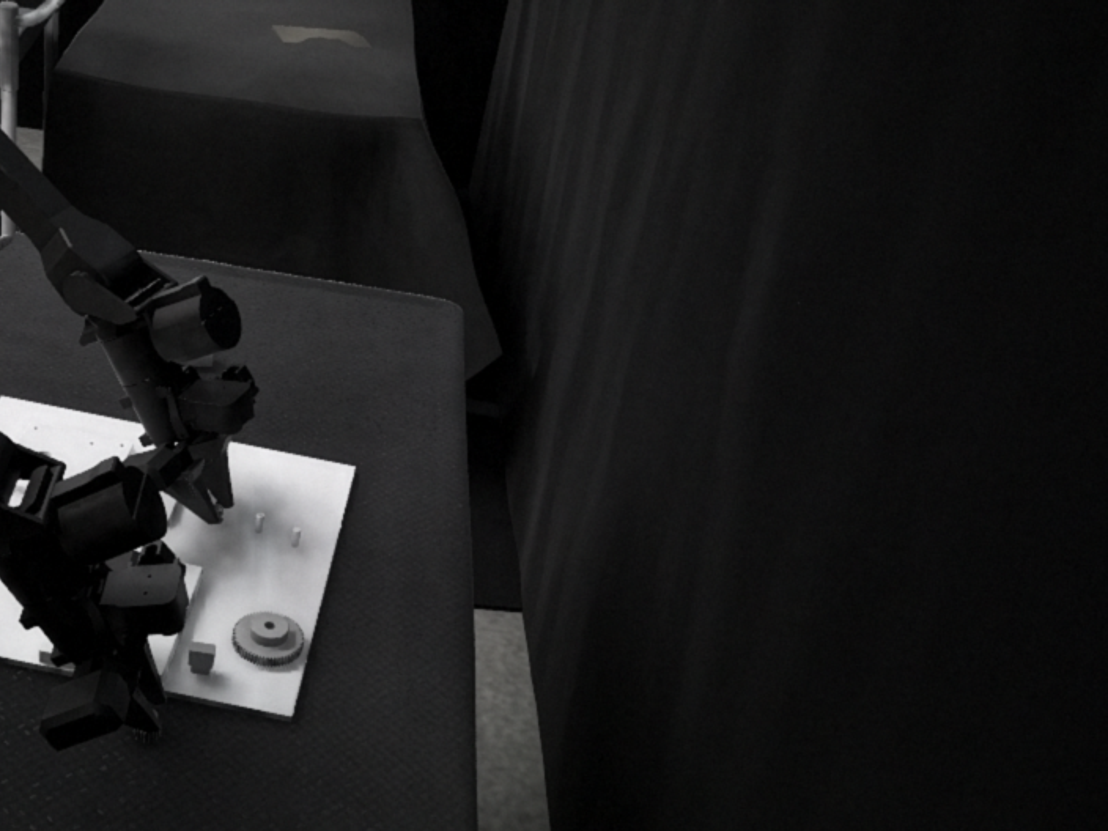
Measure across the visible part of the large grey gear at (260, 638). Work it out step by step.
Actual span ~ 6.3 cm
Edges: (231, 638), (303, 638)
Span in pixels = 303 - 231 = 72 px
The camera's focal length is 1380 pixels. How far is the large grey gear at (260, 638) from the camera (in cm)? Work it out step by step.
Distance from the camera = focal length * actual span / span in pixels = 1380 * 6.3 / 72 = 120.8 cm
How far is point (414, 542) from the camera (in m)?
1.369
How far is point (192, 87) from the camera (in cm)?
242.2
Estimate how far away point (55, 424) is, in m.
1.440
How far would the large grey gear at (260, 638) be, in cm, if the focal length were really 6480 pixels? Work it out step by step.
Distance from the camera = focal length * actual span / span in pixels = 6480 * 6.3 / 72 = 567.0 cm
